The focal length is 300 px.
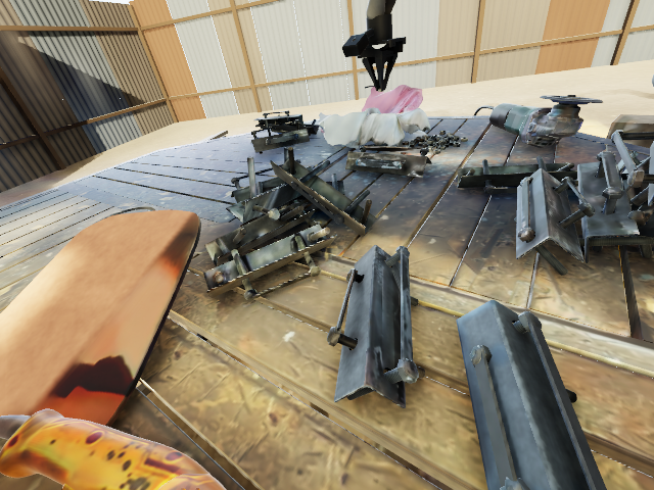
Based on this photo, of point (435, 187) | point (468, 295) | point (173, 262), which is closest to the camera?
point (468, 295)

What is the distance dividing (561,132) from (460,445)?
0.52 meters

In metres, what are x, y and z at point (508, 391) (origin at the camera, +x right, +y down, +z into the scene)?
(0.097, 0.079, 0.160)

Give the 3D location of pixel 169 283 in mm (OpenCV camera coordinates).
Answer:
(-151, 37, 287)

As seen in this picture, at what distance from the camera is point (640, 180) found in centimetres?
23.9

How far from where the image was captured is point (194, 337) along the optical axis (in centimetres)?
28.5

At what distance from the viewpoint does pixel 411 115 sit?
25.66 inches

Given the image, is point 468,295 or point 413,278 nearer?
point 468,295

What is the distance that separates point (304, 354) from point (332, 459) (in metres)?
0.08

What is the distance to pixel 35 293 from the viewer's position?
31.1 cm

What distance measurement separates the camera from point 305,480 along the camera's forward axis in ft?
0.58

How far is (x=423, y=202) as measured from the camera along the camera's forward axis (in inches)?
17.28

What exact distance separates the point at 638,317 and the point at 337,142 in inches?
23.25

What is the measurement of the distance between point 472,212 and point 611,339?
0.683 ft

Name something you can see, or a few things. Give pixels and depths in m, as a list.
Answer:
- steel bracket (550,214): 0.282 m
- angle grinder (516,117): 0.575 m
- grey bracket (543,430): 0.140 m
- white cloth rag (357,134): 0.669 m

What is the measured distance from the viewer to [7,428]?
0.672 feet

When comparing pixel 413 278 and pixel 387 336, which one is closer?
pixel 387 336

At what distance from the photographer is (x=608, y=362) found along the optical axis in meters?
0.21
